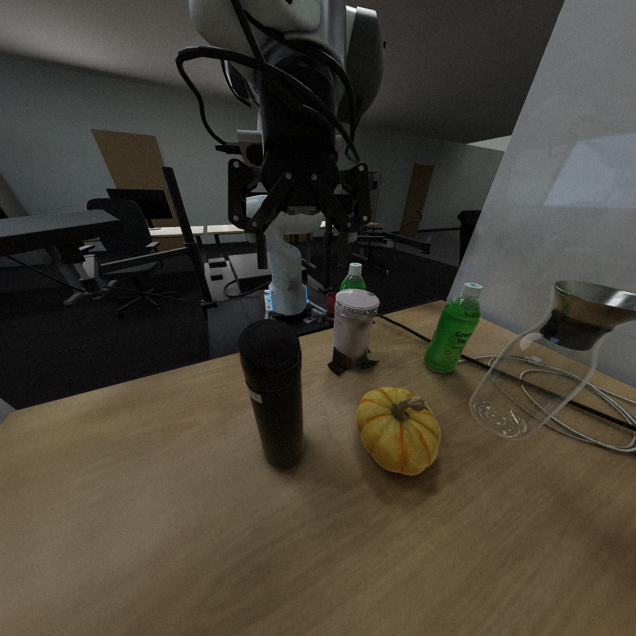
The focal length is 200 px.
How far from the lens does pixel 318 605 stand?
7.72 inches

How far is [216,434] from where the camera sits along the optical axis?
33.4 cm

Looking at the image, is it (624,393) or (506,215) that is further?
(506,215)

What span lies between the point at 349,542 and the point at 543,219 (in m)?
0.821

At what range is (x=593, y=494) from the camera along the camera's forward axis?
27.4 centimetres

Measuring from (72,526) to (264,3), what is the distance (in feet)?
1.791

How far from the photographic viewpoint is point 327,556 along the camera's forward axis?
223 mm

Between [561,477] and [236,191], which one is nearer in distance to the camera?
[236,191]

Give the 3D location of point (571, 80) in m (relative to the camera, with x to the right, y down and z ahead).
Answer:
(0.566, -0.531, 0.439)

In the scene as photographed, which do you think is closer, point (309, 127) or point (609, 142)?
point (309, 127)

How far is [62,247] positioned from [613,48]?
3.657 feet

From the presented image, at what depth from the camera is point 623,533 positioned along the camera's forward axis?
24.2 cm

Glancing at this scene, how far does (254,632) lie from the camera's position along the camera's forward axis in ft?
0.602

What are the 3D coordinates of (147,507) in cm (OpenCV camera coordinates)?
(-22.1, 24.7, 25.5)

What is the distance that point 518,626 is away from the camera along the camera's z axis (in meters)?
0.188

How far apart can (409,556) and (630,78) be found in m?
0.904

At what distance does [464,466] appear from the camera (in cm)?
30.0

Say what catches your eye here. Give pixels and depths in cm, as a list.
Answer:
- metallic flared collar [597,297]: 25.1 cm
- yellow pumpkin [409,449]: 26.1 cm
- white canister [357,329]: 40.2 cm
- green bottle [446,344]: 41.8 cm
- glass carafe [545,359]: 25.8 cm
